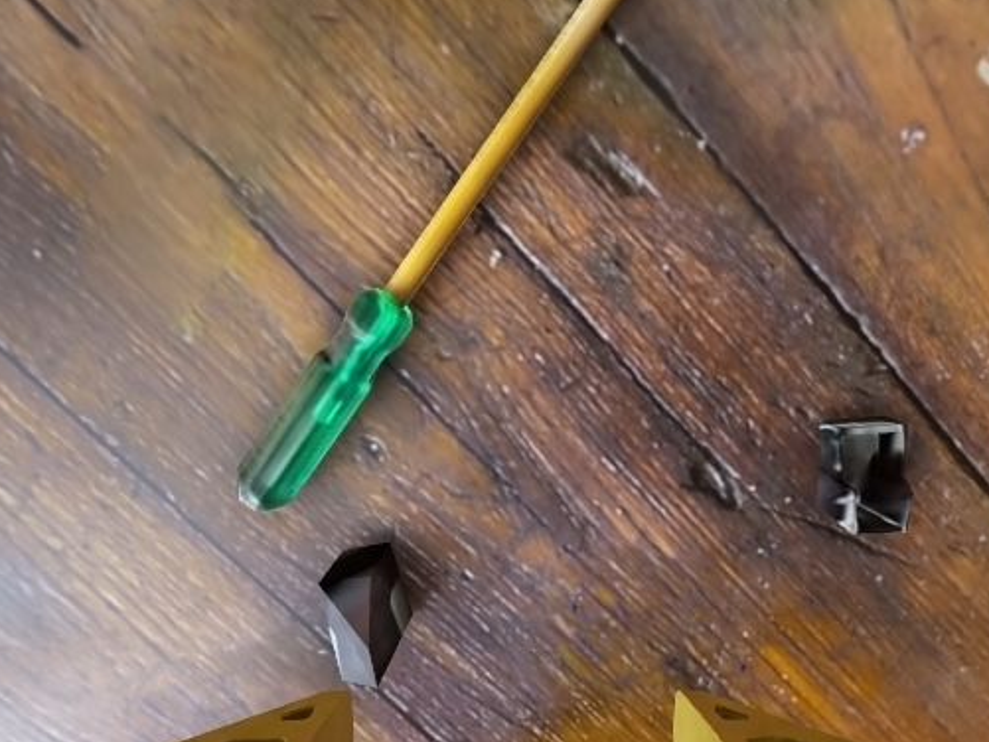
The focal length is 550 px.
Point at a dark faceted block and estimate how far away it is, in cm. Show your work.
Location: (358, 616)
Edge pixels: (352, 548), (384, 674)
Size in pixels = √((384 - 352)² + (674 - 548)²) = 130 px
True size ≈ 3.7 cm
Depth = focal length · true size / size in pixels = 550 · 3.7 / 130 = 15.7 cm
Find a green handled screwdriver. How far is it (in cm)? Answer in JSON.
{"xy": [283, 450], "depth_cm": 15.3}
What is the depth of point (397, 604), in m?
0.171
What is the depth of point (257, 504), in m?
0.155
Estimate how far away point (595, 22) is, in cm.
14.2
